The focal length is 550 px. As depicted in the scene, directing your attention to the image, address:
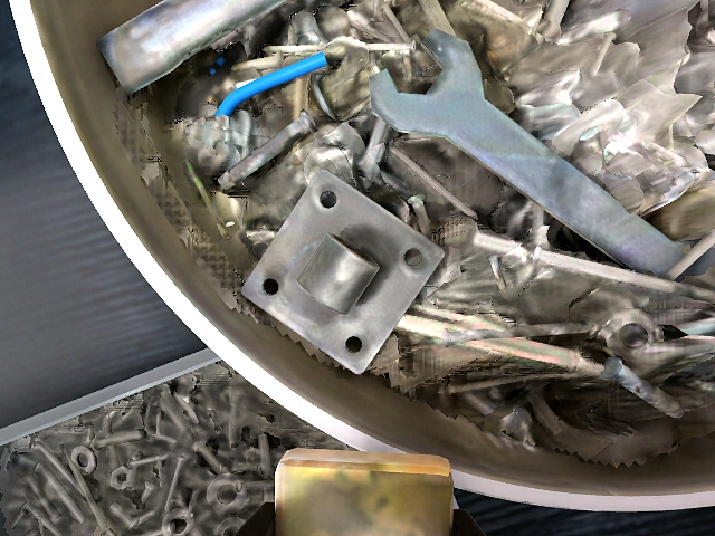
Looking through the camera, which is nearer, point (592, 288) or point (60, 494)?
point (592, 288)

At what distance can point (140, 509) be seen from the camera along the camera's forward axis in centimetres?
20.5

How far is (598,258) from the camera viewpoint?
0.136 metres

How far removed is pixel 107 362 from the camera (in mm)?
232

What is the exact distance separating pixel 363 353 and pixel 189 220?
0.054 m

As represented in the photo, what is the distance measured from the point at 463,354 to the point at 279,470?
2.02 inches

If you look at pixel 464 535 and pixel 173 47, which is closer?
pixel 464 535

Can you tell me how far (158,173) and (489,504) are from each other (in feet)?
0.642

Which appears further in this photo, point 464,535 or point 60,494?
point 60,494

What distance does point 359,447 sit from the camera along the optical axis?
12.8cm

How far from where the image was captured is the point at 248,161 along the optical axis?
0.137 m

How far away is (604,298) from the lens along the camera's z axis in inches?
5.03

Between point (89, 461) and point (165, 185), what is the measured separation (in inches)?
5.63

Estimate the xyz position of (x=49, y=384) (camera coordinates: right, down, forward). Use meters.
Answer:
(-0.131, 0.050, 0.234)

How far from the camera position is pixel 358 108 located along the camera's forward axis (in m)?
0.148

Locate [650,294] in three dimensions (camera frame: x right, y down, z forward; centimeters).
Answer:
(6.6, 0.6, 12.4)

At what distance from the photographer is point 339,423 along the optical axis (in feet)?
0.417
